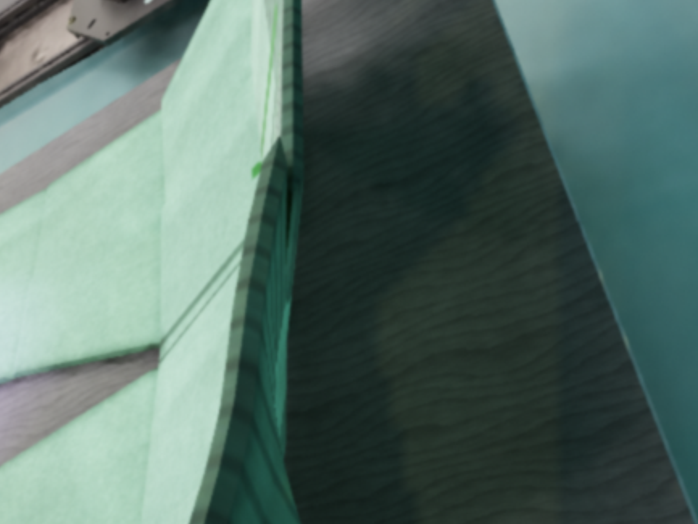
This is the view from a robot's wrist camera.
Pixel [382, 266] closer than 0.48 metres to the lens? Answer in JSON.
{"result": true}
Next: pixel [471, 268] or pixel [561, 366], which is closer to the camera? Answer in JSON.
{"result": "pixel [561, 366]"}
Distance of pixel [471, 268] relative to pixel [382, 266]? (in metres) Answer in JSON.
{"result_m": 0.033}
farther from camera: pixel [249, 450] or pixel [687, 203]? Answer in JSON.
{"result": "pixel [687, 203]"}
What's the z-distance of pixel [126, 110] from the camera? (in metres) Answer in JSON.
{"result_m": 0.420}
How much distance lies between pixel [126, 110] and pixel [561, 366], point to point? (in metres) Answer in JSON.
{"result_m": 0.298}
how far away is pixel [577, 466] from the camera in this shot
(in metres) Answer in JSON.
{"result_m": 0.195}
